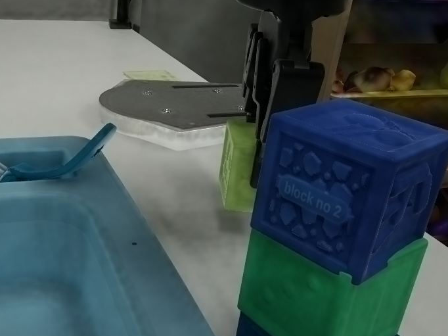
Input: Hey, which is nearer the camera, the dark blue block seen at (340, 168) or the blue utensil? Use a full sentence.
Output: Between the blue utensil and the dark blue block seen at (340, 168), the nearer to the camera turns out to be the dark blue block.
Input: 4 centimetres wide hole, the dark blue block seen at (340, 168) pass or not
Answer yes or no.
Output: No.
Input: What is the distance between the camera and the green block seen at (308, 301)? Use a full sentence.
Output: In camera coordinates, the green block seen at (308, 301) has a depth of 23.3 centimetres.
